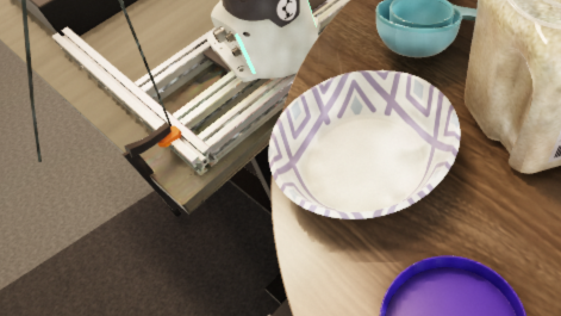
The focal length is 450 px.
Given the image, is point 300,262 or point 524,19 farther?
point 300,262

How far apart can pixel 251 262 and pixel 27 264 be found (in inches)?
33.94

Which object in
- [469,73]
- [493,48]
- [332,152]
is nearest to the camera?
[493,48]

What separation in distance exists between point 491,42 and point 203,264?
144.5 centimetres

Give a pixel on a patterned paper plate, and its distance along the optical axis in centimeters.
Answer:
(360,119), 40.6 centimeters

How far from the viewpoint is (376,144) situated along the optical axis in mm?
384

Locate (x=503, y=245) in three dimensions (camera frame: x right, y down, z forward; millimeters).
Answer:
(160, 63, 303)

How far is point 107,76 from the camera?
88.0cm

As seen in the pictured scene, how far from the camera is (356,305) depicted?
1.000 feet

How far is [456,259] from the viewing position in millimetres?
291

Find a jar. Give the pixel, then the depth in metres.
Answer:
[492, 109], 0.334 metres

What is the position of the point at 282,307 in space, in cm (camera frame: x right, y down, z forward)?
(1.1, 43.6, 131.0)

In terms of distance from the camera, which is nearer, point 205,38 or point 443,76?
point 443,76

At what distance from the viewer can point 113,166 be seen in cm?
201.6

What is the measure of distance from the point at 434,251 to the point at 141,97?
0.641 metres

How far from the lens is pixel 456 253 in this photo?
1.013 feet

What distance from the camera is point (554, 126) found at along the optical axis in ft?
0.933

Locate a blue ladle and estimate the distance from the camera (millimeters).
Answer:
(409,41), 398 millimeters

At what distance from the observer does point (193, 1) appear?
1039 millimetres

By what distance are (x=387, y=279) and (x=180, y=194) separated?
1.555ft
